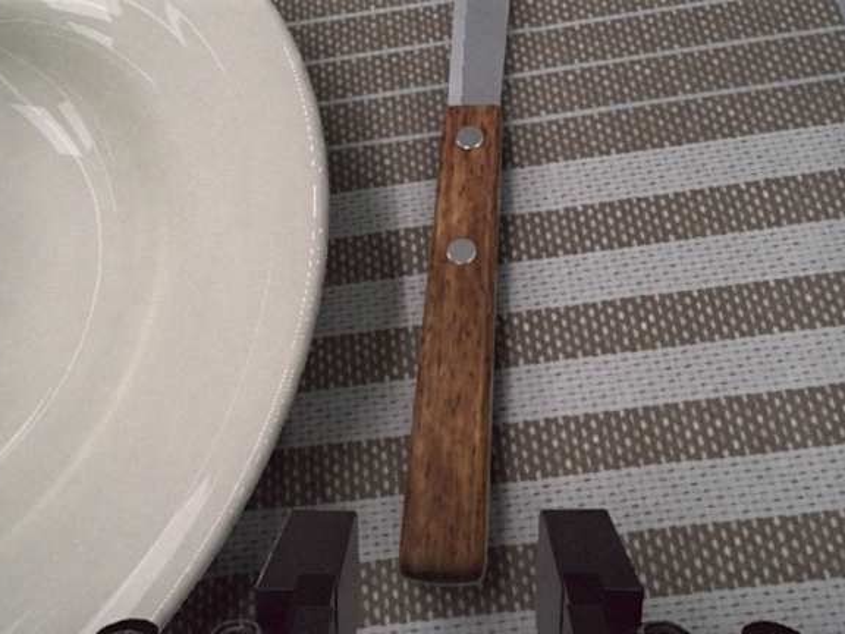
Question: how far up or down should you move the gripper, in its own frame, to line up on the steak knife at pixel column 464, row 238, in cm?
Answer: 3.1 centimetres up

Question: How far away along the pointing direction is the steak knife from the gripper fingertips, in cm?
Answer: 6.5 centimetres

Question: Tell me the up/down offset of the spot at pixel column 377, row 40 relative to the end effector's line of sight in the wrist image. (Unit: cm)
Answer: 7.3 centimetres up

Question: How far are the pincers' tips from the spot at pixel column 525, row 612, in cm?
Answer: 4.5 centimetres

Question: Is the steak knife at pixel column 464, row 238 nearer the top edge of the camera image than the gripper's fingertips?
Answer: yes

